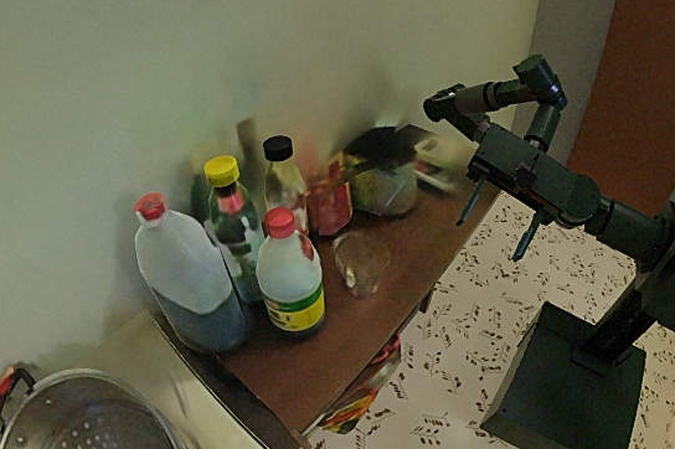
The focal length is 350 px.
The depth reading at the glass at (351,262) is 606 mm.
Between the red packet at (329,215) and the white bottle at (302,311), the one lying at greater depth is the red packet.
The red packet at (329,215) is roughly 63 mm across.
